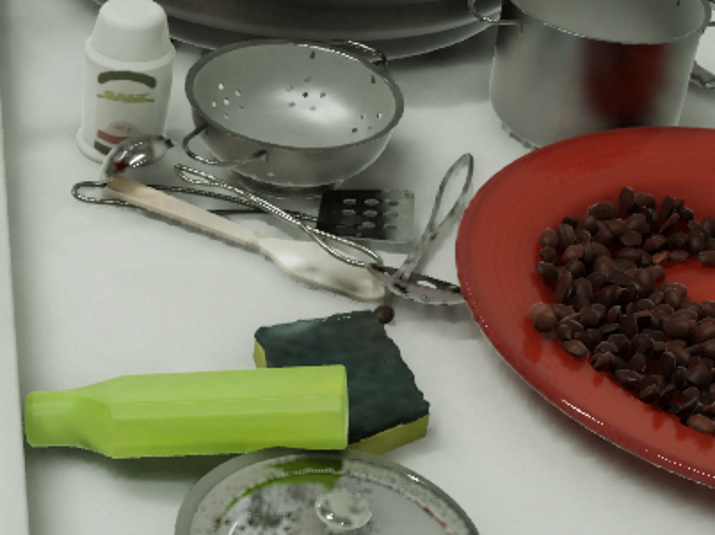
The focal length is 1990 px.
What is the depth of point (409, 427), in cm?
72.4
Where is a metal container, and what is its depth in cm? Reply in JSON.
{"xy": [584, 45], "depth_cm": 88.1}
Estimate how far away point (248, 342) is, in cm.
77.7
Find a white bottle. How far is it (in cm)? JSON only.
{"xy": [112, 103], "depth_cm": 86.8}
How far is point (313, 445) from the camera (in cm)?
67.8
